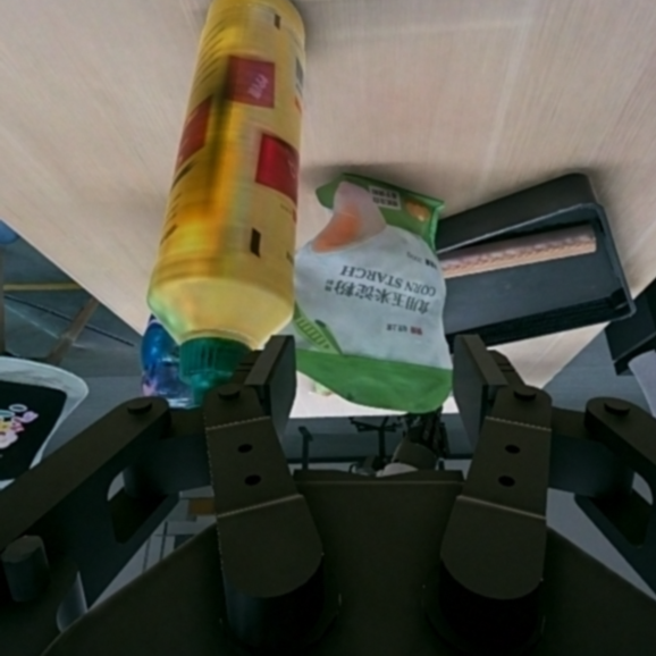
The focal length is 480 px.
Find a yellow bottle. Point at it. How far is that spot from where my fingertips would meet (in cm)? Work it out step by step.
Where the fingertips would meet: at (374, 367), depth ≈ 15.4 cm
Yellow bottle: at (224, 182), depth ≈ 20.2 cm
Ahead = object depth - fingertip depth = 20.2 - 15.4 = 4.8 cm
Right of the fingertips ≈ -6.2 cm
Down from the fingertips ≈ -7.0 cm
Straight-line distance = sqrt(ahead^2 + right^2 + down^2) = sqrt(4.8^2 + (-6.2)^2 + (-7.0)^2) = 10.5 cm
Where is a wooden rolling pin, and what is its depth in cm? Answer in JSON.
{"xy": [486, 258], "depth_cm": 48.8}
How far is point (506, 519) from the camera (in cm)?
6.4
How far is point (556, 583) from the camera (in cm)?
6.4
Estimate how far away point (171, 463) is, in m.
0.106
